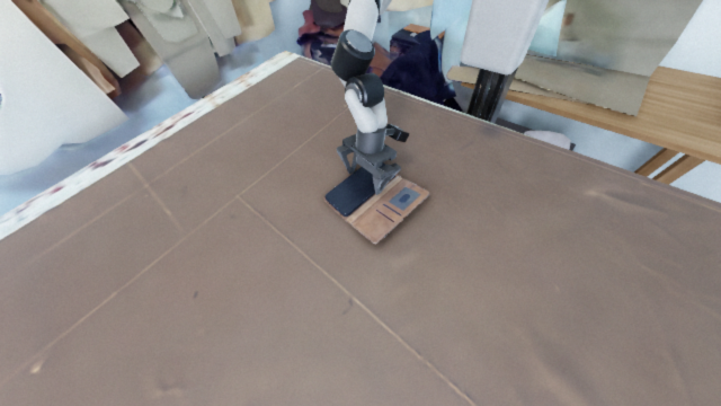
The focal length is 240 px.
How much distance separates the camera from the smartphone @ (385, 215)?
51.3 cm
If I drew a straight line from the smartphone @ (385, 215) to the spot at pixel (214, 65), how long would it be?
150.3 cm
Under 100 cm from the camera, the spot at pixel (459, 250)? Write 1 for yes and 0 for no.
1
What depth would a depth sensor at the camera report for the spot at pixel (214, 65)?
140.3 cm
What's the camera depth reading for the spot at pixel (484, 367)?
36.5 cm
Next, the distance between the spot at pixel (514, 382) and the spot at pixel (548, 73).
120.1 cm
Give me the range from the camera to the spot at pixel (548, 73).
103.2 cm
